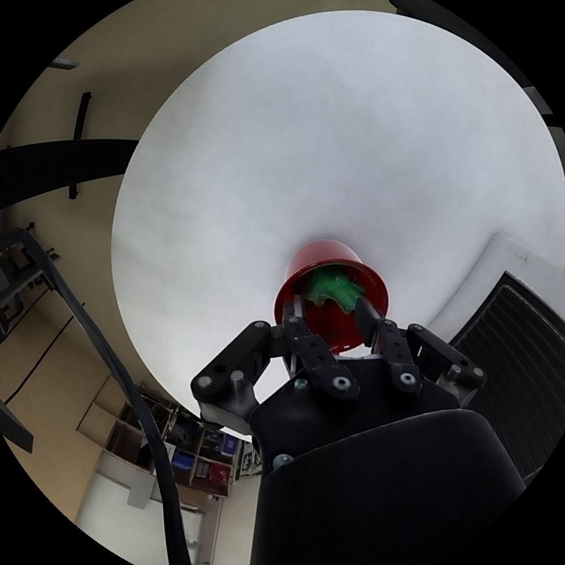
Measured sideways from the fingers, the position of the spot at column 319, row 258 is 0.8 cm to the left.
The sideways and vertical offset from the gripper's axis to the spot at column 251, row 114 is 6.4 cm to the left and 16.4 cm up.
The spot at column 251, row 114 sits 18.1 cm from the gripper's fingertips.
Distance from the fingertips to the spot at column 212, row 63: 25.1 cm.
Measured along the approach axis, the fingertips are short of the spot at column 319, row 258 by 0.8 cm.
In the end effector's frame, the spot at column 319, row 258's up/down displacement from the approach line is 3.7 cm up.
